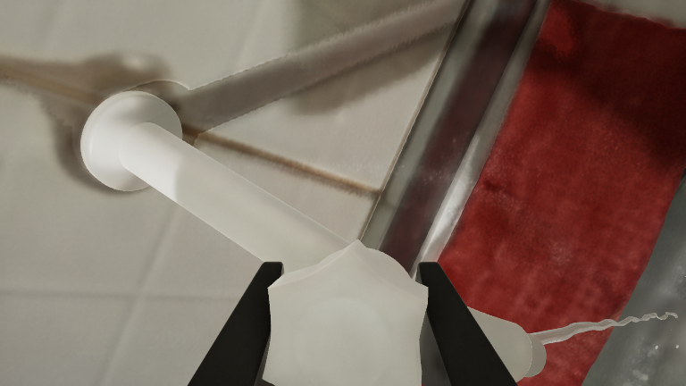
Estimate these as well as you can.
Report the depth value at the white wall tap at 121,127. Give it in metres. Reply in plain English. About 0.20 metres from the camera.
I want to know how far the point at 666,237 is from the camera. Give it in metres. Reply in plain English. That's 0.35 metres.
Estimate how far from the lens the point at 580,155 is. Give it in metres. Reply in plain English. It's 0.34 metres away.
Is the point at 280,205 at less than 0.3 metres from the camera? Yes
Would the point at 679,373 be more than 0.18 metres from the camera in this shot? Yes
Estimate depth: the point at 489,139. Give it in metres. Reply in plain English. About 0.36 metres from the camera.
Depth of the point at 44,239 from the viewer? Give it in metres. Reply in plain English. I'd estimate 0.21 metres.
